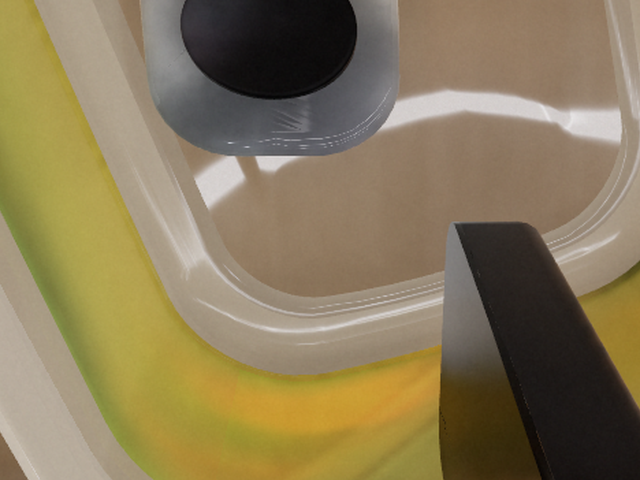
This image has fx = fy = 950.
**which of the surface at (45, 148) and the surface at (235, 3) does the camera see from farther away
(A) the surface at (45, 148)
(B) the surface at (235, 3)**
(A)

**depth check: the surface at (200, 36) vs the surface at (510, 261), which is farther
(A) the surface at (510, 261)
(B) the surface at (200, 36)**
(B)

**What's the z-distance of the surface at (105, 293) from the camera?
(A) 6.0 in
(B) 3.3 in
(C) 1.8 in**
(A)

